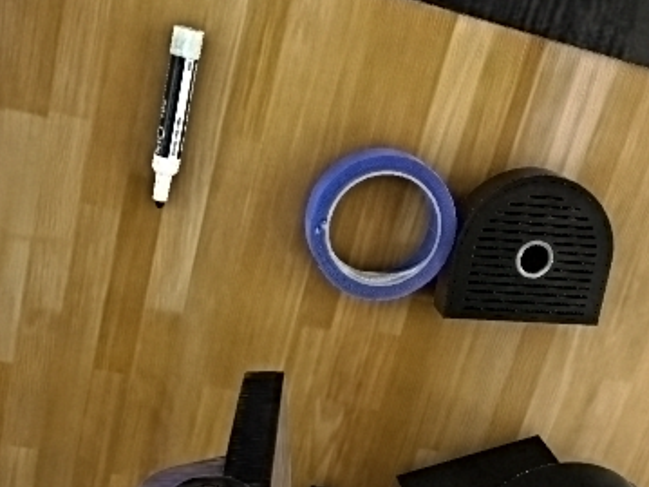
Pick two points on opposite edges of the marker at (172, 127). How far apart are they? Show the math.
Physical span ≈ 11.6 cm
Edges: (159, 207), (189, 27)
Span in the image = √((189 − 159)² + (207 − 27)²) = 182 px
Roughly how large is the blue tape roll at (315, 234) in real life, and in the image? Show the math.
Physical span ≈ 10.5 cm
Edges: (327, 171), (432, 276)
Span in the image = √((432 − 327)² + (276 − 171)²) = 148 px
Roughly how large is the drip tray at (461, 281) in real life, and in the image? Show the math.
Physical span ≈ 10.0 cm
Edges: (527, 316), (534, 181)
Span in the image = √((534 − 527)² + (316 − 181)²) = 135 px
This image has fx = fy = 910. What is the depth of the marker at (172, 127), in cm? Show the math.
Distance from the camera = focal length × physical span / span in the image = 910 × 11.6 / 182 = 58.0 cm
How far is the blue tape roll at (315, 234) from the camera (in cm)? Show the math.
Distance from the camera = focal length × physical span / span in the image = 910 × 10.5 / 148 = 64.6 cm
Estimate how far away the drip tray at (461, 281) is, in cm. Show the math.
Distance from the camera = focal length × physical span / span in the image = 910 × 10.0 / 135 = 67.4 cm
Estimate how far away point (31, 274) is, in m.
0.618
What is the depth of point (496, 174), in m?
0.653
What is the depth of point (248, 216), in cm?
63.1
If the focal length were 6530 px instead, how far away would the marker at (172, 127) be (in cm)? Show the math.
Distance from the camera = focal length × physical span / span in the image = 6530 × 11.6 / 182 = 416.2 cm
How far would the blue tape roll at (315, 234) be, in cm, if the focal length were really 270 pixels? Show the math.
Distance from the camera = focal length × physical span / span in the image = 270 × 10.5 / 148 = 19.2 cm
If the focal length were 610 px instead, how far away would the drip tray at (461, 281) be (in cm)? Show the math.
Distance from the camera = focal length × physical span / span in the image = 610 × 10.0 / 135 = 45.2 cm
